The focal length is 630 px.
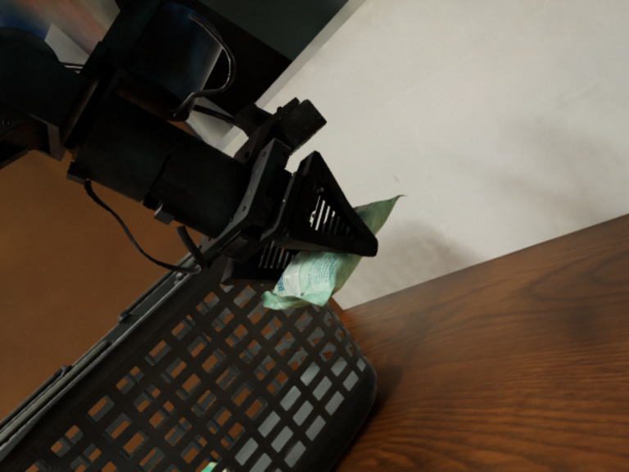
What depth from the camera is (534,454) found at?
0.490 meters

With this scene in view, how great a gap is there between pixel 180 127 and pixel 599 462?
910 millimetres

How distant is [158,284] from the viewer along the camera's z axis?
90.5 cm

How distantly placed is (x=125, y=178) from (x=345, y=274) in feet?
0.512

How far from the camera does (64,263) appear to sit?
1.014 meters

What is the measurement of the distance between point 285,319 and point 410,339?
23.1cm

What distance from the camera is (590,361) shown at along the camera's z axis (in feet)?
1.752

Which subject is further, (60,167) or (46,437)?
(60,167)

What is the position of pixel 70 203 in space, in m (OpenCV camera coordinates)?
(-0.402, -0.053, 1.040)

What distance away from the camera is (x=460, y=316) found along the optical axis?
0.796m

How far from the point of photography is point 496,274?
0.822 m

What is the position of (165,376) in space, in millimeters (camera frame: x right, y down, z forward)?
(-204, 193, 865)

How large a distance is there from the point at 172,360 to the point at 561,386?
1.175ft

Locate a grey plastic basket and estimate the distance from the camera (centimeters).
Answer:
(279, 428), 66.4 centimeters

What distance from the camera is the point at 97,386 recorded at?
0.576m

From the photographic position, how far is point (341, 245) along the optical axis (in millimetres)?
428

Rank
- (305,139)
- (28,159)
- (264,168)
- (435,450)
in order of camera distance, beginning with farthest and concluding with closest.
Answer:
(28,159), (435,450), (305,139), (264,168)
